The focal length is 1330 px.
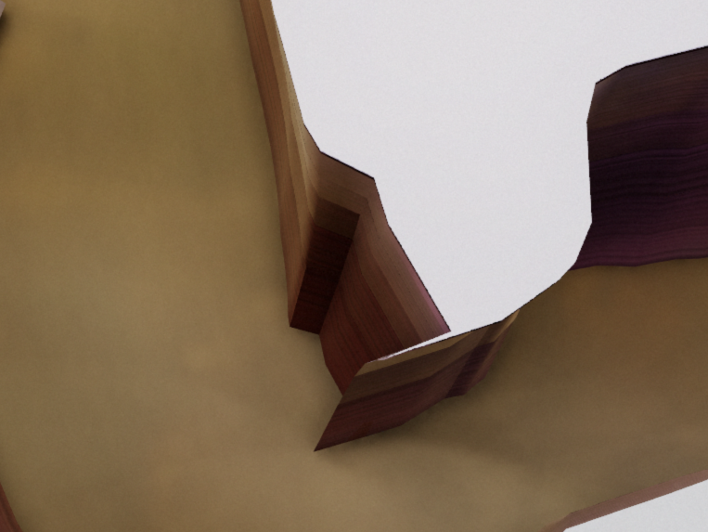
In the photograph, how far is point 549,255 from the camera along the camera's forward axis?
0.27 metres

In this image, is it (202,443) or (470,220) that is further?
(202,443)

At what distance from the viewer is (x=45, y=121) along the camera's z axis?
38.8 centimetres

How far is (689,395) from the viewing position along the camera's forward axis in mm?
366

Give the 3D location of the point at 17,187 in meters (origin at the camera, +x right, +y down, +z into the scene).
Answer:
(-0.096, -0.023, 0.383)

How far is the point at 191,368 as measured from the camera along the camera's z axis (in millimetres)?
369

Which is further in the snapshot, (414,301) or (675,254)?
(675,254)

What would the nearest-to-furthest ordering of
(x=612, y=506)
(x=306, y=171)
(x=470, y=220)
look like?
(x=470, y=220) < (x=612, y=506) < (x=306, y=171)

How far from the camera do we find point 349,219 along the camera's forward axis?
0.32m

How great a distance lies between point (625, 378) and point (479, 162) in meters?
0.12

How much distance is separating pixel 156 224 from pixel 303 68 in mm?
112

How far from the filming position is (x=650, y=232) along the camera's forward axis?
0.36m

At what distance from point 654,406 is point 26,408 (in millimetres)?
172

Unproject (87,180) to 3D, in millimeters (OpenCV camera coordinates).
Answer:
(-76, -24, 384)

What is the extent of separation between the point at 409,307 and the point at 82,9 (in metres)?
0.16

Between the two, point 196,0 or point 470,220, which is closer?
point 470,220

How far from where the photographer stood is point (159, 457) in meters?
0.36

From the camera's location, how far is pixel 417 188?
276mm

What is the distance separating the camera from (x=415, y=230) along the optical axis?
27.4 centimetres

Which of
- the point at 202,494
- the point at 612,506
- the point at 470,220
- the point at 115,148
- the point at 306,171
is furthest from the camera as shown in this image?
the point at 115,148

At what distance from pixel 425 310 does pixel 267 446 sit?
95mm

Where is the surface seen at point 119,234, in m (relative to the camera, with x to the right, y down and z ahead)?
(-0.066, -0.009, 0.379)
